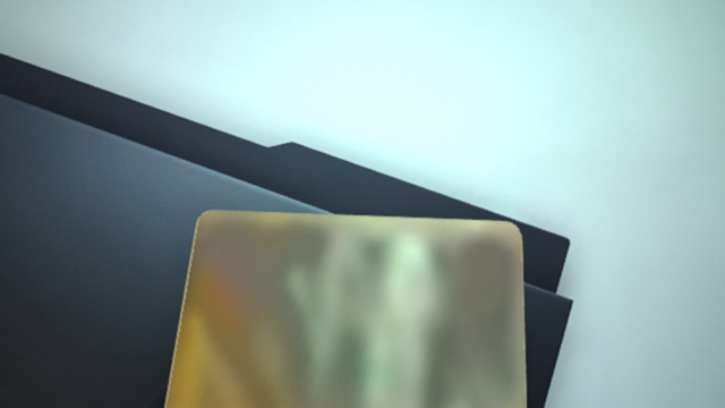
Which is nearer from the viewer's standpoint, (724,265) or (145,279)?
(145,279)

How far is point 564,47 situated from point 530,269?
0.317ft

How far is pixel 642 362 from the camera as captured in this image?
16.4 cm

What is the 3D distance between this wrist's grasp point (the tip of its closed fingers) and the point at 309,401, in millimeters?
24

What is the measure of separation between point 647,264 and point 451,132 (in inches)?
3.35

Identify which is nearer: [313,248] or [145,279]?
[313,248]

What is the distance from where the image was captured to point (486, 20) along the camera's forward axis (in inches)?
7.59

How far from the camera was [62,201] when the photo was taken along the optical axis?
0.15 meters

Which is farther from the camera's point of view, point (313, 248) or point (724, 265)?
point (724, 265)

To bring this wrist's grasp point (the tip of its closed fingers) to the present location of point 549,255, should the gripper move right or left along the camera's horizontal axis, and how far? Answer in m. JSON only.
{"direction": "right", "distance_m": 0.063}

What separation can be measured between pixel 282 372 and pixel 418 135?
0.12m

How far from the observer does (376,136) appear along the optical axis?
0.599 ft

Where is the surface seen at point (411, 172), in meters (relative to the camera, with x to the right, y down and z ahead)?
(0.019, -0.012, 0.179)

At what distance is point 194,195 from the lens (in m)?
0.15

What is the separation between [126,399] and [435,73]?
154 mm

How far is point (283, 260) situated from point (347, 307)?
0.58 inches

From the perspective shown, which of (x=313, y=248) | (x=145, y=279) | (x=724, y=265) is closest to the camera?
(x=313, y=248)

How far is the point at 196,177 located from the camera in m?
0.15

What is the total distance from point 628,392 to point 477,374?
0.11m

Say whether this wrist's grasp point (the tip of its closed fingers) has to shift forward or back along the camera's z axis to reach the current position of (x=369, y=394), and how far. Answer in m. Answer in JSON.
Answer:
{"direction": "back", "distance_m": 0.023}

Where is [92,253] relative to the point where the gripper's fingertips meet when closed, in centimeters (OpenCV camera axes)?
(-7.8, -2.5, 4.2)

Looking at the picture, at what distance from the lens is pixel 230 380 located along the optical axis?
81mm

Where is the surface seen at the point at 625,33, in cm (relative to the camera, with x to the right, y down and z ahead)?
(10.6, -6.9, 19.1)

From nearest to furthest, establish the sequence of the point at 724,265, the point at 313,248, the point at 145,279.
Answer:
the point at 313,248 → the point at 145,279 → the point at 724,265

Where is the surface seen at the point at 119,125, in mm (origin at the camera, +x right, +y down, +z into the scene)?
(-82, -27, 161)

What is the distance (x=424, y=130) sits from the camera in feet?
0.60

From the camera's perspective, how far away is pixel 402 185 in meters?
0.15
